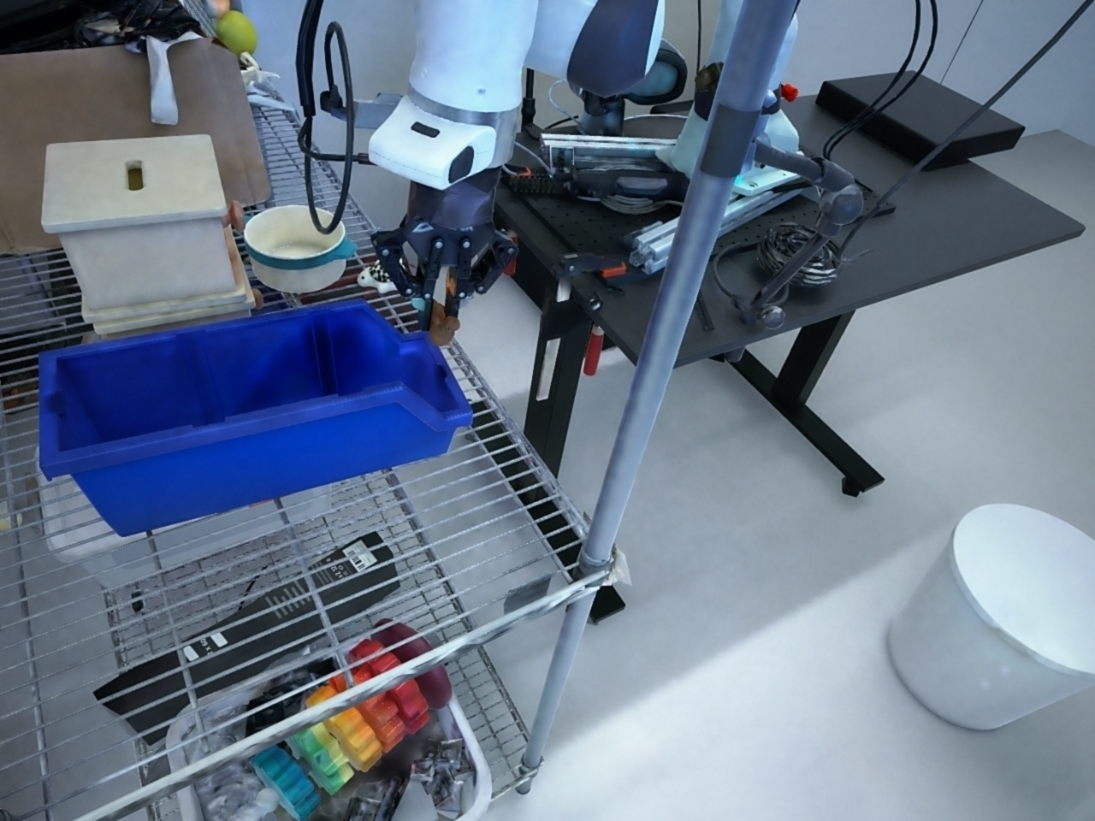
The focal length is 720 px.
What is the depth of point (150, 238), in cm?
66.5
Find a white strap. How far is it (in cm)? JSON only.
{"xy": [165, 95], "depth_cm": 91.4}
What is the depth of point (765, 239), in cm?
103.4
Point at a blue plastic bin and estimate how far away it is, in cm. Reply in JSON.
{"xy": [189, 427], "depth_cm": 58.8}
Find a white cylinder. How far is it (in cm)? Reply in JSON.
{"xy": [948, 646], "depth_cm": 129.0}
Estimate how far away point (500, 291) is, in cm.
217.1
